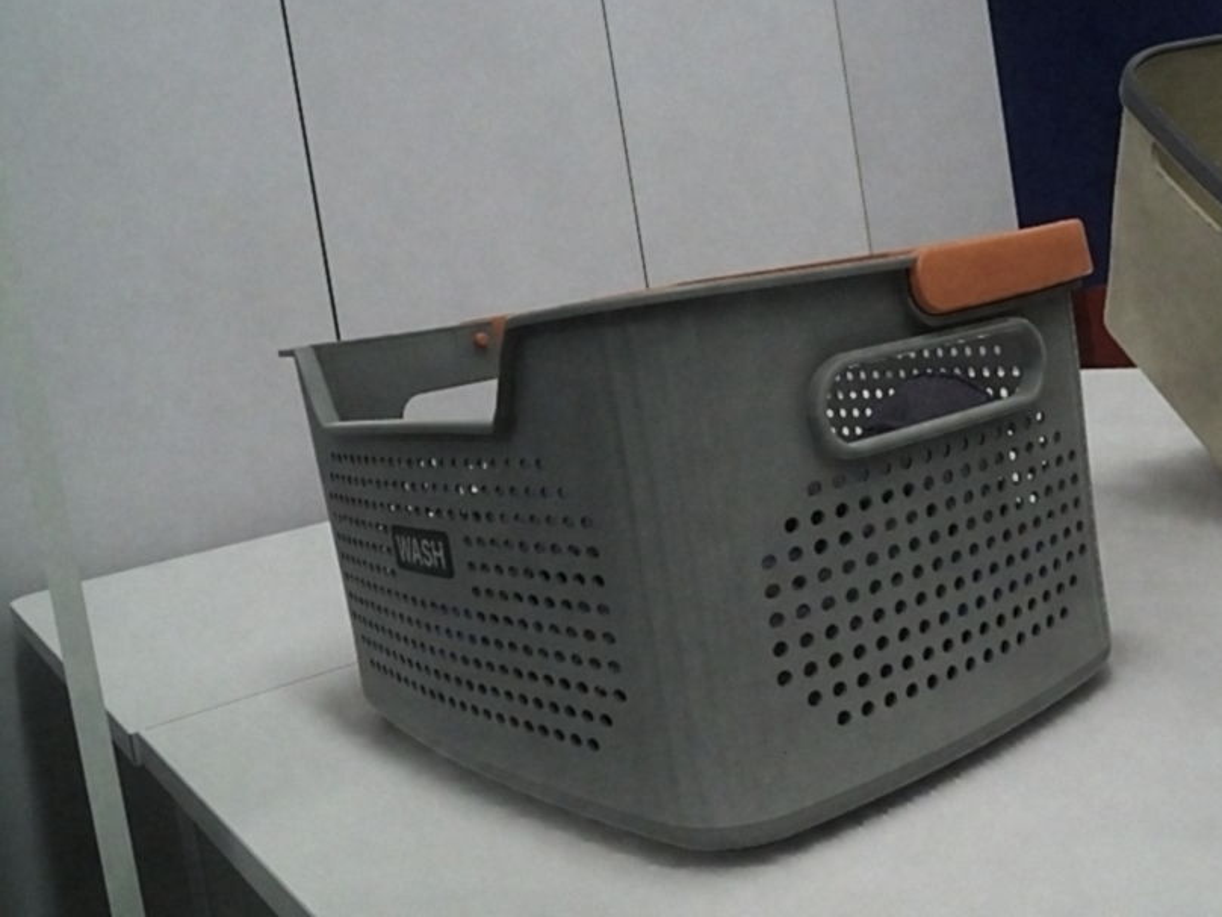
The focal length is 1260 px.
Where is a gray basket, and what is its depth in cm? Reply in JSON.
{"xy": [744, 435], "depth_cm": 41.8}
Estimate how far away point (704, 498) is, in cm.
41.5
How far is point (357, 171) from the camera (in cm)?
139.1
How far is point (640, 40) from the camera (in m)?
1.635
